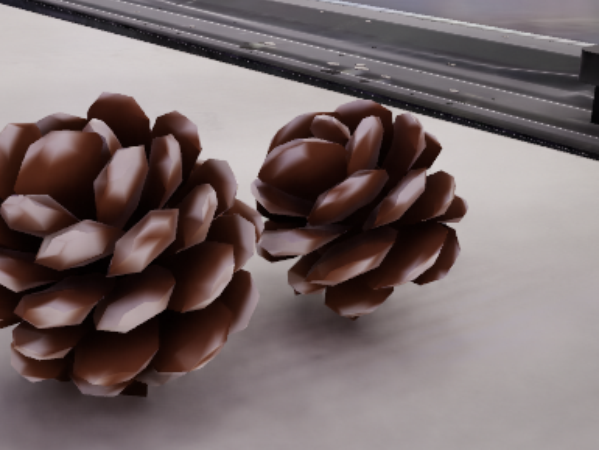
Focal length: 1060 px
The brown pine cone ornament at [70, 198] is at a depth of 5.2 inches.
The surface at [123, 358] appears at a camera distance of 5.2 inches.
Of the surface at [520, 240] and the surface at [329, 84], the one with the larger depth is the surface at [329, 84].
Of the surface at [112, 229] and the surface at [394, 61], the camera is farther from the surface at [394, 61].
The vector from the brown pine cone ornament at [70, 198] to the surface at [339, 193] has a length of 1.8 inches.
The picture puts the surface at [339, 193] at a depth of 6.3 inches.
The picture puts the surface at [203, 226] at a depth of 5.3 inches.
